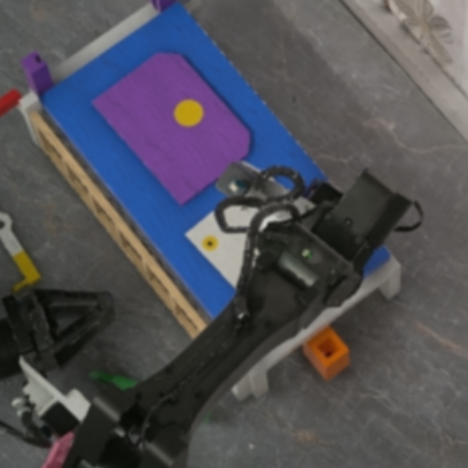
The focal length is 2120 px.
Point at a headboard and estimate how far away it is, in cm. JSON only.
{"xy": [176, 131], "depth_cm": 221.9}
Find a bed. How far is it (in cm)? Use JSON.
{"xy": [55, 113], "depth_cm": 223.1}
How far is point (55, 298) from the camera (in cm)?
211.6
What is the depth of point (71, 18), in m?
2.38
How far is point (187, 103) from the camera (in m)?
2.23
